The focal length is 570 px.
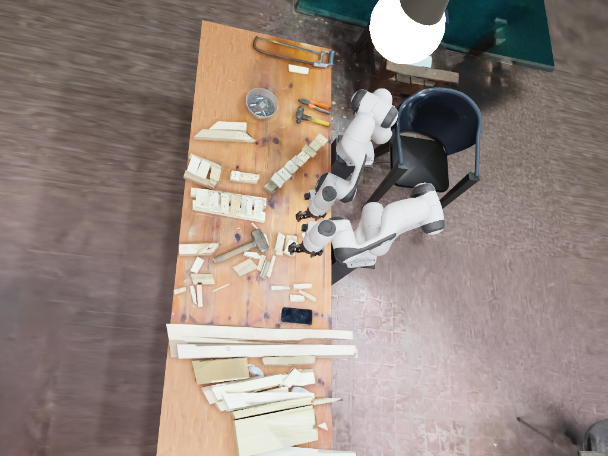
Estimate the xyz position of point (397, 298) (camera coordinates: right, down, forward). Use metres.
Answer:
(0.628, 0.476, 3.800)

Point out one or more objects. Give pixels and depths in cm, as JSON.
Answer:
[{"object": "wooden slat", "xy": [212, 373], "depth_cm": 247.4}, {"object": "long slat", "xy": [293, 334], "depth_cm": 267.2}, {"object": "black chair", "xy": [456, 129], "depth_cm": 373.0}, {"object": "pointed plank", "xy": [243, 138], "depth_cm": 292.3}]

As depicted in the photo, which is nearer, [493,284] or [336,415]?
[336,415]

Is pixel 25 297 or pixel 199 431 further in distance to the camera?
pixel 25 297

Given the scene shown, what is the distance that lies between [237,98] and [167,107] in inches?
35.68

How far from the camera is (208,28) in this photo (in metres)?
3.12

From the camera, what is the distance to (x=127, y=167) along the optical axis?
3517 mm

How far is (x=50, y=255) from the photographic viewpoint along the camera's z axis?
3.21 m

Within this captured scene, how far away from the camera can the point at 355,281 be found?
12.275ft

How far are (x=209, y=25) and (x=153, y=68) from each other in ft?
2.75

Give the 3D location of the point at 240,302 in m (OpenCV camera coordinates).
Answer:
(-0.299, 0.349, 2.655)

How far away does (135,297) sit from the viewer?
3269 mm

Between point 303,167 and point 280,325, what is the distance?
85.4cm

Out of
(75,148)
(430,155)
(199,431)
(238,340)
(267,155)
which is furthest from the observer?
(430,155)

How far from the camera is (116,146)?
139.37 inches

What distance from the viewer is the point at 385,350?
3647 millimetres

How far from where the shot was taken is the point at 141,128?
3632 mm

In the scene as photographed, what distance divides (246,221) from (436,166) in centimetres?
155.0
